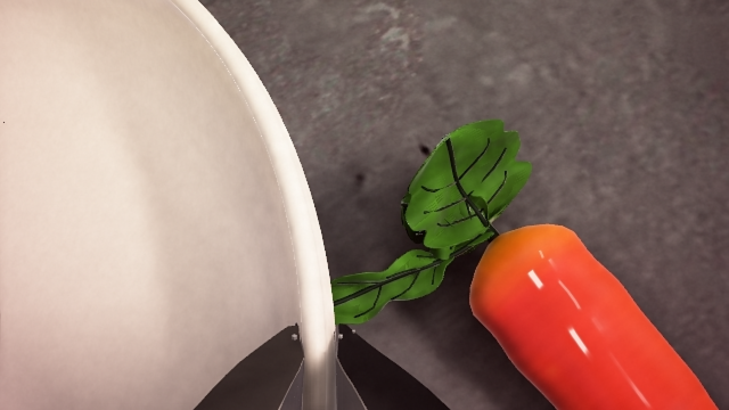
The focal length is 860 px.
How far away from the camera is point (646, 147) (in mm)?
285

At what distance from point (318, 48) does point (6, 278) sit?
0.163m

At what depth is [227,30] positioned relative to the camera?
32.7cm

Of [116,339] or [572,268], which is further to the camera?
[572,268]

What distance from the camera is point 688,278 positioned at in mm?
266

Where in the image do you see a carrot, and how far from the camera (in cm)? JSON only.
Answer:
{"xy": [567, 339], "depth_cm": 23.0}

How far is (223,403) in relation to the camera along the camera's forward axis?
0.337 feet

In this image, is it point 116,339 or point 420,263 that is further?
point 420,263

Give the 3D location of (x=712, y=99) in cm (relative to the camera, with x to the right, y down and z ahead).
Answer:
(11.6, -3.5, 28.8)

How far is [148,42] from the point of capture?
0.175 m

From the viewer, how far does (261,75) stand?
31.7cm

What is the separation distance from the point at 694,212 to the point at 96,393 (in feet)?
0.633

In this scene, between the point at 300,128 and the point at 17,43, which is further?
the point at 300,128

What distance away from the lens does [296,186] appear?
131mm

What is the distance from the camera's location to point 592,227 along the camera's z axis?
277 millimetres

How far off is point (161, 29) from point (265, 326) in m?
0.063

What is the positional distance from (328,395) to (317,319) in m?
0.011

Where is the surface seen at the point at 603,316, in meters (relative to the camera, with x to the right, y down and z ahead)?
(0.064, 0.030, 0.231)
